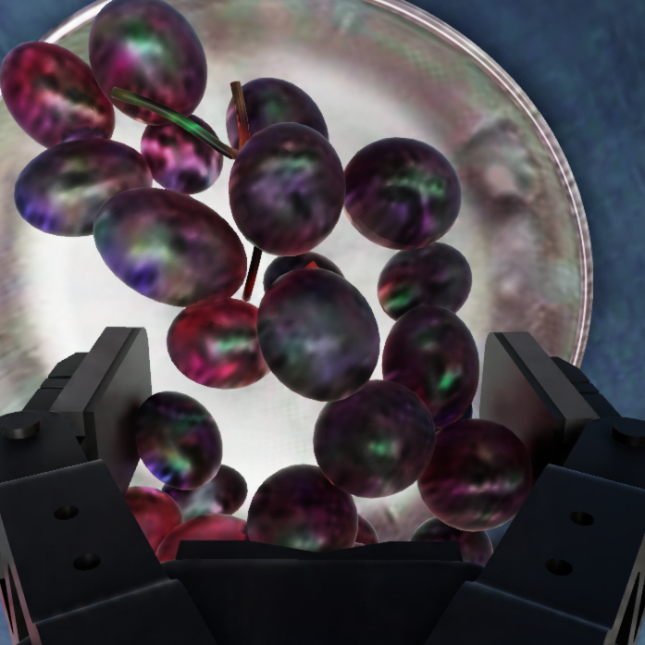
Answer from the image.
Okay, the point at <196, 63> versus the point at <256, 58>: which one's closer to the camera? The nearer one is the point at <196, 63>.
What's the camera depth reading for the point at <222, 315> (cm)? I'd estimate 11.7 cm.
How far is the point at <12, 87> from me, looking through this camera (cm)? Around 12.6 cm.
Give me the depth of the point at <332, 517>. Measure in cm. Around 12.6 cm.
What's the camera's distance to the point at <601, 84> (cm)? Maybe 17.0 cm.
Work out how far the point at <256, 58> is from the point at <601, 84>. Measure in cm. About 7.2 cm apart.
